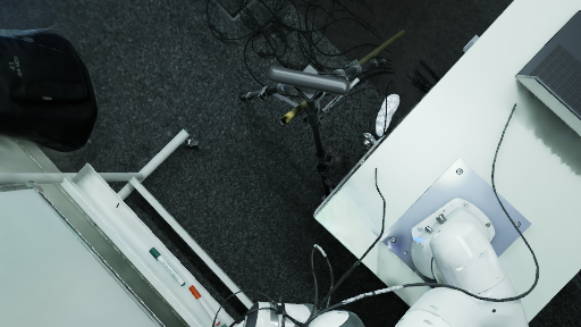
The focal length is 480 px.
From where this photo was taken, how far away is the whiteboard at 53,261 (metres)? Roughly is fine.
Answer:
1.0 metres.
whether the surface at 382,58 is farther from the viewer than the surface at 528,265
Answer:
Yes.
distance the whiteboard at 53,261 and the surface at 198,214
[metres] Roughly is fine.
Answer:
1.0 metres.
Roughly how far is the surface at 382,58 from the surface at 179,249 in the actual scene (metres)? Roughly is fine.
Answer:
1.2 metres.
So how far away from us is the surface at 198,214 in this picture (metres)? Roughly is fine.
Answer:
2.1 metres.
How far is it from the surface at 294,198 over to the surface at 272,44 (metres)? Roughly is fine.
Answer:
0.7 metres.
